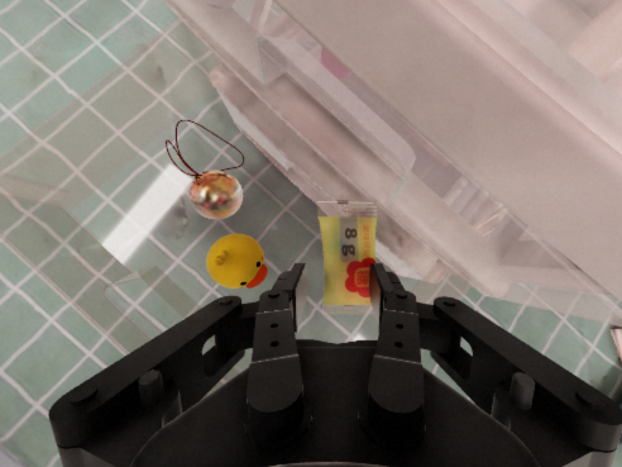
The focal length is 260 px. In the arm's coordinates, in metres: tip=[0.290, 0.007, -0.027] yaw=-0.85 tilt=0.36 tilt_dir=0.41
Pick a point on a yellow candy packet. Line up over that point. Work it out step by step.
Yellow candy packet: at (345, 247)
Spot straight below the gripper: (336, 280)
Offset right in the image ≈ 0.005 m
Offset up in the image ≈ 0.021 m
Image right, in the arm's axes = (cos(yaw), sin(yaw)) = (cos(-0.85), sin(-0.85)) = (0.660, -0.751)
Image up, in the arm's axes = (-sin(yaw), cos(yaw)) = (0.751, 0.660)
Move = offset right × image right + offset up × image up = 0.005 × (0.660, -0.751) + 0.021 × (0.751, 0.660) = (0.019, 0.010) m
Target = tip + move = (0.290, 0.007) + (0.019, 0.010) = (0.309, 0.017) m
Length of the move = √(0.019² + 0.010²) = 0.021 m
Lined up already (within 0.02 m)? 0.021 ≥ 0.02, so no
